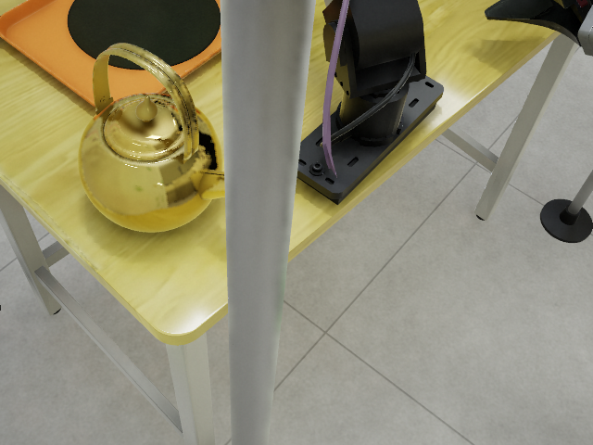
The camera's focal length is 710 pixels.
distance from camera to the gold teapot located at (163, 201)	24 in
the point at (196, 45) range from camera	32 in
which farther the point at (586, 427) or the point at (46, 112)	The point at (586, 427)
